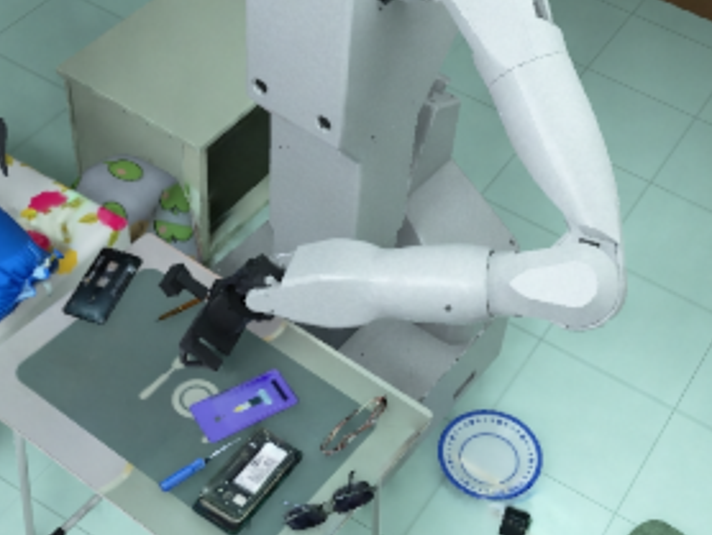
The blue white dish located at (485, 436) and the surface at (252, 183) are 2.7 feet apart.
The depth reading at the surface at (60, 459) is 6.0 feet.
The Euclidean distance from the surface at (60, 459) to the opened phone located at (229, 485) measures 0.8 feet.
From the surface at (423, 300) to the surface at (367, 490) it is 1.1 feet.
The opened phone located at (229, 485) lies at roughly 5.8 feet from the camera.
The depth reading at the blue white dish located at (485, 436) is 8.4 feet.
